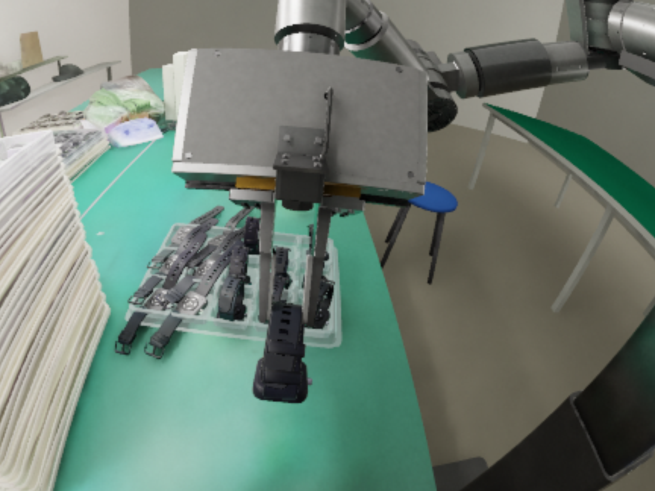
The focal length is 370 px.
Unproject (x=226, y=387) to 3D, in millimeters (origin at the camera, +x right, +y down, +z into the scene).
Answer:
(-118, 168, 403)

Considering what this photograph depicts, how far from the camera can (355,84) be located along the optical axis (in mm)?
211

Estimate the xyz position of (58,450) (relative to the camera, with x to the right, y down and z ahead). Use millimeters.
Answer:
(-285, 219, 275)

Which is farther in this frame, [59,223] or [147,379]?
[147,379]

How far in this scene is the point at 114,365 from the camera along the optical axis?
392mm

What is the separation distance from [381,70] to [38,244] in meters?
0.341

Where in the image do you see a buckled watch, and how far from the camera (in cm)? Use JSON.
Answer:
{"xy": [281, 356], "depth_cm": 20.7}

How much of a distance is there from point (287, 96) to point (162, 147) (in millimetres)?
927

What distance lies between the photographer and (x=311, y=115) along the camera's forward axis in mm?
208

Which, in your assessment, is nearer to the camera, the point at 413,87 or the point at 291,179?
the point at 291,179

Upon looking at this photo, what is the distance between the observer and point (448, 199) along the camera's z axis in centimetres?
173.3

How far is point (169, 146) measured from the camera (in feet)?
3.280

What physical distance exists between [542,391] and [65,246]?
5.692 feet

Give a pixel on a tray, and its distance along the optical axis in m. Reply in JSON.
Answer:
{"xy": [37, 446], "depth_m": 0.235}

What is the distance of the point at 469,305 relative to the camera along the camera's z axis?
1764mm

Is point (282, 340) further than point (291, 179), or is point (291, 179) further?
point (282, 340)

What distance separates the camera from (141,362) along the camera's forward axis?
0.405 metres

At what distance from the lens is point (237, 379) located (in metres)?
0.415

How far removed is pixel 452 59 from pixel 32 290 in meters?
0.618
